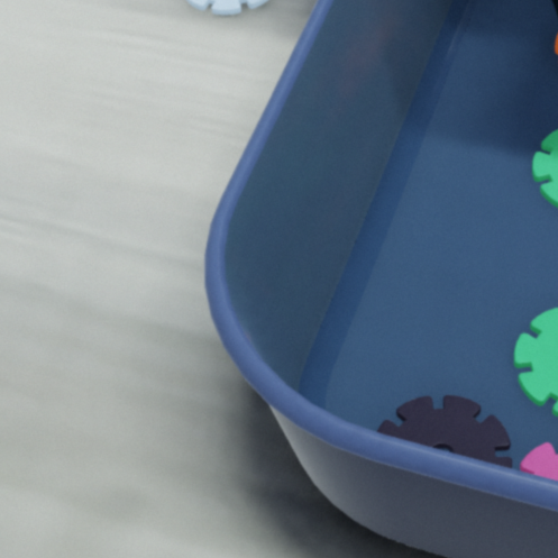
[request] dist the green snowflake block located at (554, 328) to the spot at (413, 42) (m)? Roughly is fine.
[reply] 0.10m.
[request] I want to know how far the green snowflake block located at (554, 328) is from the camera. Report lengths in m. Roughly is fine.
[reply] 0.31m.
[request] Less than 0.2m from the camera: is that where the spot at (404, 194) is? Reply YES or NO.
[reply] NO.
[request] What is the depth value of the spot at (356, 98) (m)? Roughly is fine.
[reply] 0.32m.
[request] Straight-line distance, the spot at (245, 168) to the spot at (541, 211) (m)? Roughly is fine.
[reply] 0.10m.
